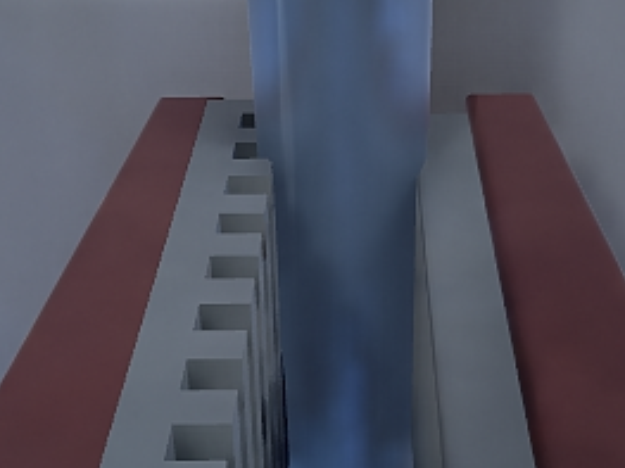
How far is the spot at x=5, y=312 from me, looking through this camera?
Maybe 119 millimeters.

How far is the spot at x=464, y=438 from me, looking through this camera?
Maybe 44 millimeters.

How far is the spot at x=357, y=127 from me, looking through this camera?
Maybe 60 millimeters.

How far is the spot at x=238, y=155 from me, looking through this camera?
Maybe 66 millimeters.

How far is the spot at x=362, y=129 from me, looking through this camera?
Maybe 60 millimeters.

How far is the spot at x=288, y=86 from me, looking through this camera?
Maybe 59 millimeters.

